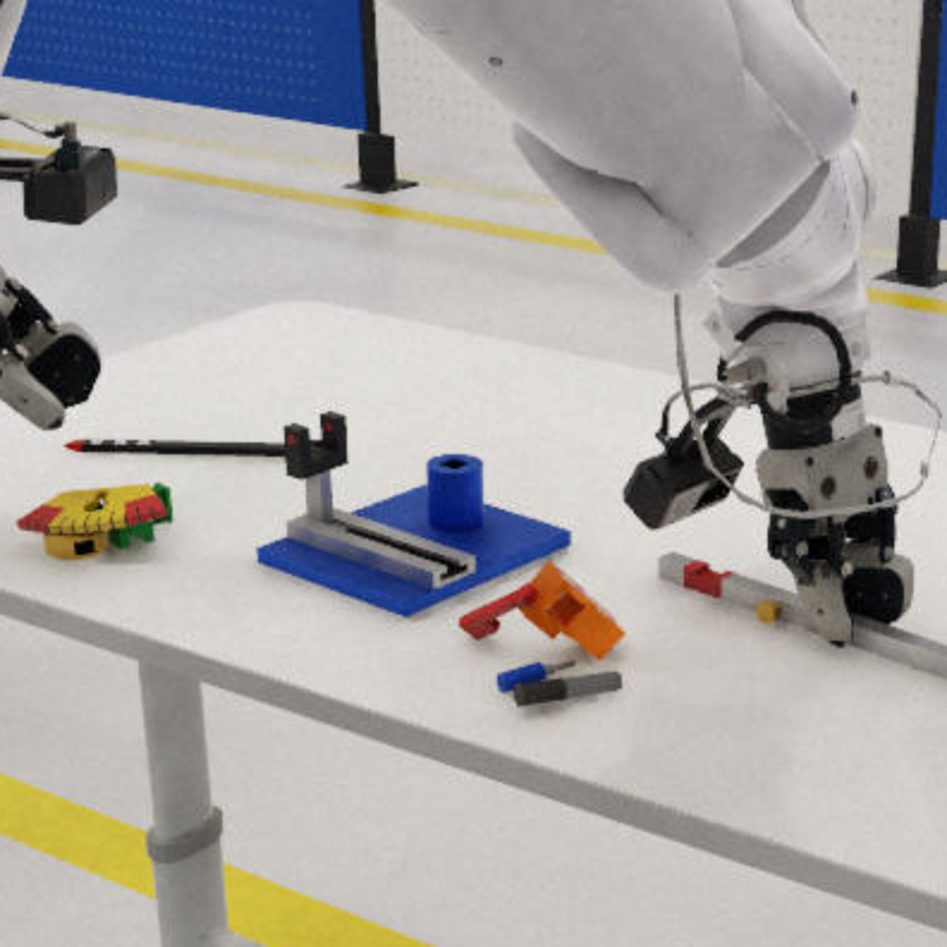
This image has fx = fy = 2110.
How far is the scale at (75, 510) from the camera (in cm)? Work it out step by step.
True size ≈ 9.1 cm
Edges: (21, 517), (162, 503)
Size in the image = √((162 − 21)² + (517 − 503)²) = 142 px
Depth = focal length × true size / size in the image = 2110 × 9.1 / 142 = 135.2 cm
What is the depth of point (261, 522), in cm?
138.3
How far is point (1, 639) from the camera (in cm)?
291.9
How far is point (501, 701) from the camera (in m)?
1.149
